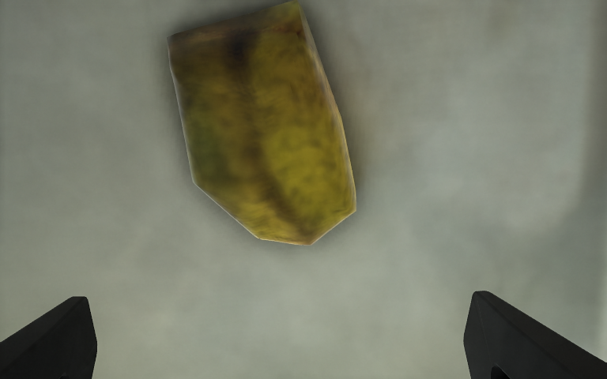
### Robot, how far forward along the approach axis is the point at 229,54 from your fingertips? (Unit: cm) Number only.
4.6

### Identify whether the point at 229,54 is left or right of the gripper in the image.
left

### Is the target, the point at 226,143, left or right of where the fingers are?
left

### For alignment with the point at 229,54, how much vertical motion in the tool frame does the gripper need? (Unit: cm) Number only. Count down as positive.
-4.0

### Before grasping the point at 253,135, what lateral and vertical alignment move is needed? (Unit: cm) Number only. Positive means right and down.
(-0.7, -2.1)

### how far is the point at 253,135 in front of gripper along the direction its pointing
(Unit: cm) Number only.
4.3

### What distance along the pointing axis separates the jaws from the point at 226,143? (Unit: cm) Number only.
4.2

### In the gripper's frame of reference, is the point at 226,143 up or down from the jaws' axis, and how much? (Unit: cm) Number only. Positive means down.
-1.9

